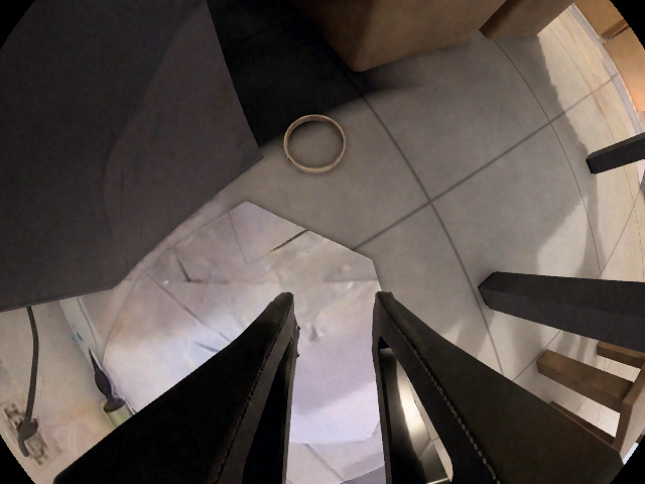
<question>between the spot at pixel column 589, row 282 and the beige tape roll seen at column 332, row 122 which is further from camera
Use a full sentence.</question>
<answer>The beige tape roll seen at column 332, row 122 is more distant.</answer>
<question>between the spot at pixel column 435, row 193 and the spot at pixel column 69, row 269 which is further from camera
Tell me briefly.</question>
<answer>The spot at pixel column 435, row 193 is more distant.</answer>
<question>how far away is the spot at pixel column 506, row 121 from the camera in this shot
(Unit: cm) Tell me briefly.</question>
<answer>It's about 37.3 centimetres away.</answer>
<question>Give me the range from the camera to the spot at pixel column 315, row 197. (Unit: cm) Use a full sentence.</question>
<answer>The camera is 35.6 centimetres from the spot at pixel column 315, row 197.</answer>
<question>Tell me the distance between the camera and the spot at pixel column 453, row 153. (Unit: cm) Tell me briefly.</question>
<answer>About 36.6 centimetres from the camera.</answer>
<question>How far are the spot at pixel column 69, row 269 and the beige tape roll seen at column 332, row 122 from each other, in cm? Tell me briefly.</question>
<answer>Roughly 39.7 centimetres.</answer>
<question>Give me the range from the camera to the spot at pixel column 296, row 155. (Unit: cm) Tell me briefly.</question>
<answer>Looks like 35.5 centimetres.</answer>
